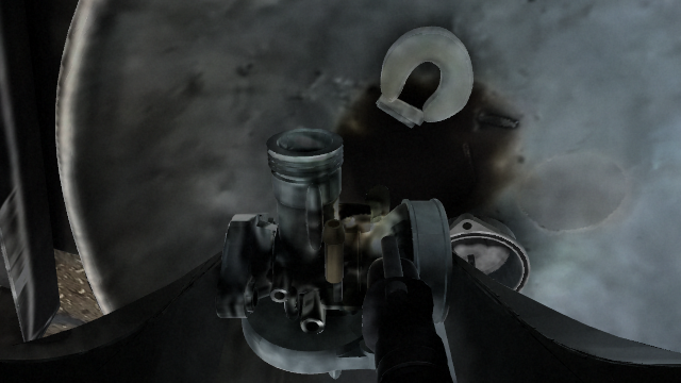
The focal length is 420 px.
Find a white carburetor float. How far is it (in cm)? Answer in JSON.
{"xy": [446, 97], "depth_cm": 17.7}
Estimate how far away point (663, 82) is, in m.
0.16
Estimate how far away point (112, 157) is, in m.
0.13
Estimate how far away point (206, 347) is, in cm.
12.0
